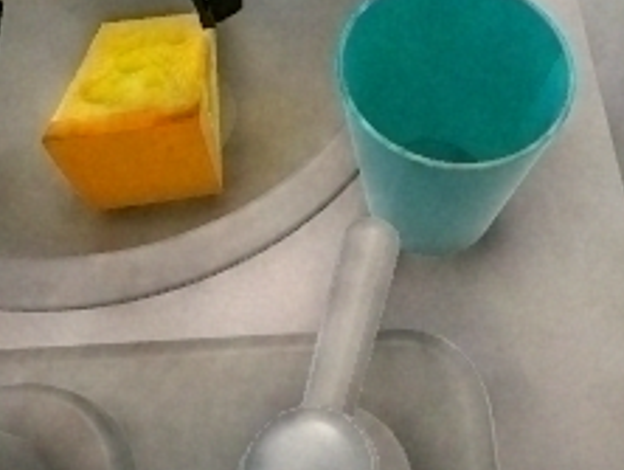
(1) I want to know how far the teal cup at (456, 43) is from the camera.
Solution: 0.135 m
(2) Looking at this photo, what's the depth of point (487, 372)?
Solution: 0.145 m
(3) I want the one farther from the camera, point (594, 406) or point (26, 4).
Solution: point (26, 4)
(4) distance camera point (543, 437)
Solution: 0.139 m
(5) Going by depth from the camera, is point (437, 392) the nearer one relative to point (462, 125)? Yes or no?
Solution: yes
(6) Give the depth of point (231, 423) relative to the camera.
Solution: 0.132 m
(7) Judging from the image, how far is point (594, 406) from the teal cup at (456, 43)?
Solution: 0.077 m
